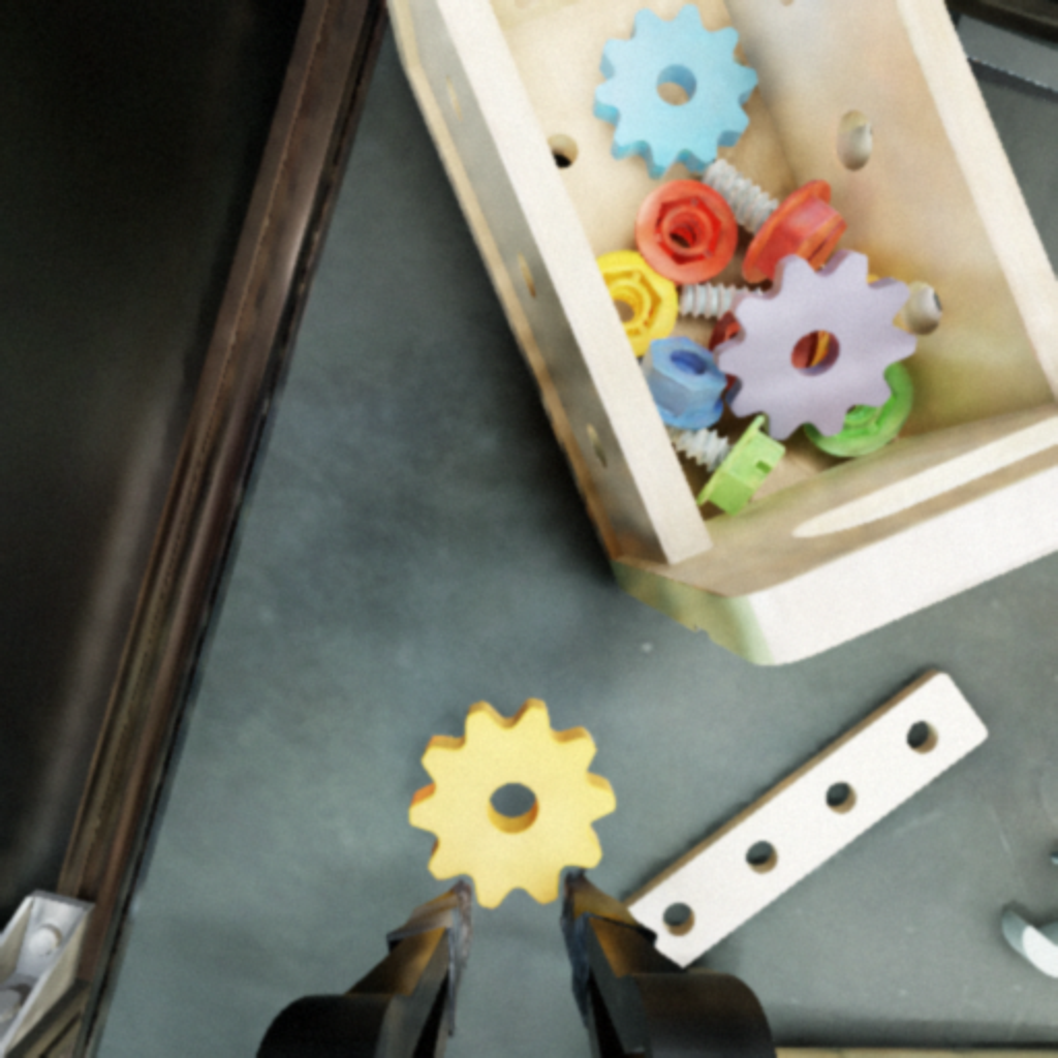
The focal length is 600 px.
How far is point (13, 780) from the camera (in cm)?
17.2
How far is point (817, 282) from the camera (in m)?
0.166
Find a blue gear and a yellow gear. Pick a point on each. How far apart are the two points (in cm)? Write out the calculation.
Blue gear: pixel (716, 125), depth ≈ 19.9 cm
Yellow gear: pixel (521, 844), depth ≈ 15.9 cm
Difference across the image ≈ 22.7 cm
Depth difference = 19.9 - 15.9 = 4.0 cm
Straight-line distance = √(difference across the image² + depth difference²) = √(22.7² + 4.0²) = 23.0 cm
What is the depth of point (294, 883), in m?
0.217
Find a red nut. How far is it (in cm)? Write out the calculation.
Pixel: (709, 218)
Edges: (649, 195), (723, 269)
Apparent size = √((723 - 649)² + (269 - 195)²) = 105 px
Real size ≈ 3.4 cm
Distance from the camera = focal length · real size / apparent size = 600 · 3.4 / 105 = 19.4 cm
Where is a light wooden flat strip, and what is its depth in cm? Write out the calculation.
Pixel: (800, 811)
Edges: (780, 783), (833, 853)
Apparent size = √((833 - 780)² + (853 - 783)²) = 88 px
Real size ≈ 3.1 cm
Distance from the camera = focal length · real size / apparent size = 600 · 3.1 / 88 = 21.1 cm
